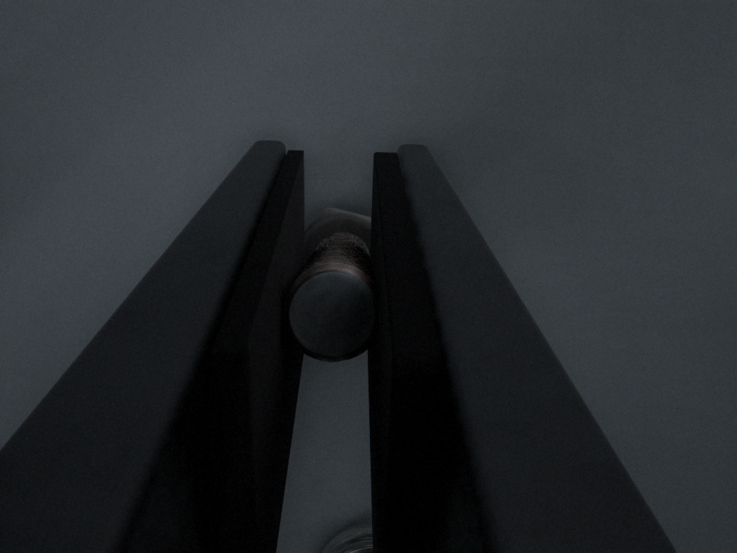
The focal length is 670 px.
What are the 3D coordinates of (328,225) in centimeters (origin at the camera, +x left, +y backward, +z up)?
(0.7, -11.4, 0.9)

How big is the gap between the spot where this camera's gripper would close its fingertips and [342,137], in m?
0.03

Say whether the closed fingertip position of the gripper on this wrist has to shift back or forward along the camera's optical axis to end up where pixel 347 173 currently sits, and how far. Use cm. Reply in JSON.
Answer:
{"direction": "forward", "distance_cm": 2.7}

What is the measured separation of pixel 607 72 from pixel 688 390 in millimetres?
61

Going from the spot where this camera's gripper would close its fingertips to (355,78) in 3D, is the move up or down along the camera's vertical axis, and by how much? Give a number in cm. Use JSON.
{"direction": "up", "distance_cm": 3.1}

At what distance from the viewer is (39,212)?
119 mm

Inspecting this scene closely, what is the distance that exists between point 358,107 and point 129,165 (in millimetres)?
42

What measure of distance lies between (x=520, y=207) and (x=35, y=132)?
3.42 inches

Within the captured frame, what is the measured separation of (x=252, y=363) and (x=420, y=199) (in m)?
0.03

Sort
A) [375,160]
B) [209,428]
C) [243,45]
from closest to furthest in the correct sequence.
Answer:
[209,428]
[375,160]
[243,45]

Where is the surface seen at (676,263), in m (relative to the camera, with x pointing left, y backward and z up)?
(-0.056, -0.123, 0.002)

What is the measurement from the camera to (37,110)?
0.12m

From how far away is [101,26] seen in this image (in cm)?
11.6

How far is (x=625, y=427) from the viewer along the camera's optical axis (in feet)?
0.41

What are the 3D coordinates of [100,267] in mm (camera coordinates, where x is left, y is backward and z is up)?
(48, -121, 2)

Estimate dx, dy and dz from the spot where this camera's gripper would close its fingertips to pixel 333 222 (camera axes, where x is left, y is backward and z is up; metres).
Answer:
(0.002, -0.021, 0.006)

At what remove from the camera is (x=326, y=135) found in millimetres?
119

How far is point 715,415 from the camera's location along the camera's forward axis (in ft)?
0.41

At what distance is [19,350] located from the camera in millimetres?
122

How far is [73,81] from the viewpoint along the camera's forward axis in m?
0.12

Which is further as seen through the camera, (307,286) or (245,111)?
(245,111)

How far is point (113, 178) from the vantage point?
119mm

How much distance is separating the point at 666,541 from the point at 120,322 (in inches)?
1.25

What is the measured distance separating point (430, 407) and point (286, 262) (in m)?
0.03

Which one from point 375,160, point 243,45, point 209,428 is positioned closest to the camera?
point 209,428

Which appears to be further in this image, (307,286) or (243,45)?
(243,45)
